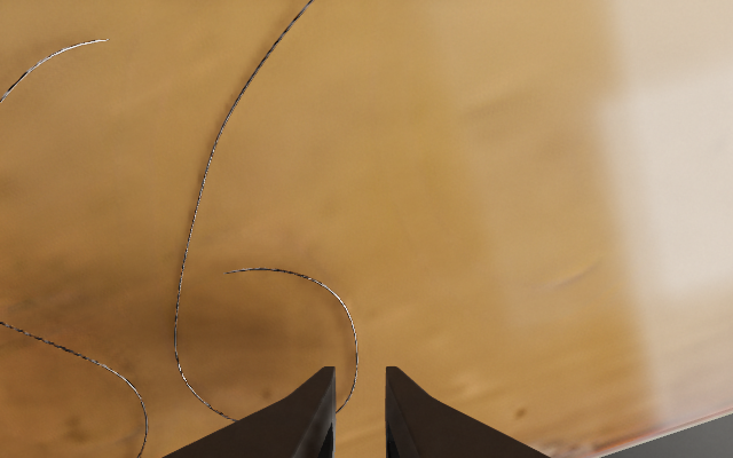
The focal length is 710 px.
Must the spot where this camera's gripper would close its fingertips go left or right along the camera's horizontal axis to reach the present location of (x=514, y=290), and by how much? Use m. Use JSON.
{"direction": "right", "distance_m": 0.040}

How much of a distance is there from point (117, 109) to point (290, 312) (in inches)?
2.59

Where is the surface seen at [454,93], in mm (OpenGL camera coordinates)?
(20, 32, -165)

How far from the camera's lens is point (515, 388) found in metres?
0.194

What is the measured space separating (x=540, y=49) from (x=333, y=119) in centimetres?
5.0

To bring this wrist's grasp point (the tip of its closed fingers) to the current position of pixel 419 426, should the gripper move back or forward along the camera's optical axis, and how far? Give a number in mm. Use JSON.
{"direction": "back", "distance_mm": 57}

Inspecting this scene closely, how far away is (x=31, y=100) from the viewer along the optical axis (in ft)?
0.545

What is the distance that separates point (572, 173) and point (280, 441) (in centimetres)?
10.2

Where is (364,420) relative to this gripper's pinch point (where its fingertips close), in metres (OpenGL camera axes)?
(0.001, -0.015, -0.026)

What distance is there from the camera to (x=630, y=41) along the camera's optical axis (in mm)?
161

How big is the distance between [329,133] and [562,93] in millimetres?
55

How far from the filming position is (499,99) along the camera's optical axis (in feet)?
0.543

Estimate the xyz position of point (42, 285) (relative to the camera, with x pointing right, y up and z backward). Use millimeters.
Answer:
(-84, -15, -183)

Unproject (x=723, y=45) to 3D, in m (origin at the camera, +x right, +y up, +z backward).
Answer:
(0.081, 0.042, -0.161)

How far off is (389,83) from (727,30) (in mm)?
77

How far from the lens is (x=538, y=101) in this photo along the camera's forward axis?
0.544 ft

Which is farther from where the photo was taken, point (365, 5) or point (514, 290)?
point (514, 290)

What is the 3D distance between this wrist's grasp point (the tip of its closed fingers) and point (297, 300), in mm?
29

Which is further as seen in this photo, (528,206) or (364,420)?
(364,420)

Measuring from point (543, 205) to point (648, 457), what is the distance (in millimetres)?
582

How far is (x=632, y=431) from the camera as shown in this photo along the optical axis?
0.651ft

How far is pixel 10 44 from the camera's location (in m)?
0.161

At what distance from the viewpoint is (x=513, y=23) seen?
160mm

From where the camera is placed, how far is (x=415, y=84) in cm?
16.4

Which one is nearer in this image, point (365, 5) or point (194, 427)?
point (365, 5)
